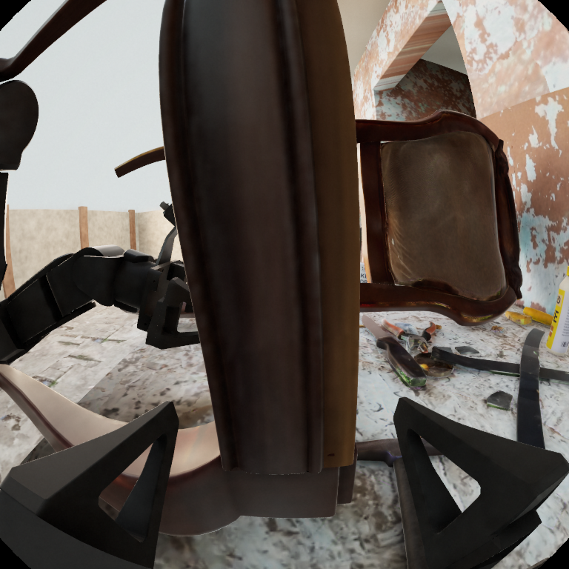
distance from the dark grey scrap near [504, 404] to the black strap near [482, 367] is roughly 10.3 centimetres
In the comparison between the black strap near [482, 367] and the dark grey scrap near [504, 404], the closer to the camera is the dark grey scrap.
The camera sees the kitchen knife near [389, 342] at a depth of 42.4 centimetres.
Of point [447, 159] and point [272, 434], the shallower in depth is point [272, 434].
The nearer to the camera, of point [369, 419] and point [457, 369], is point [369, 419].
The segment joining the kitchen knife near [389, 342] and point [457, 369] has a length of 13.0 centimetres.
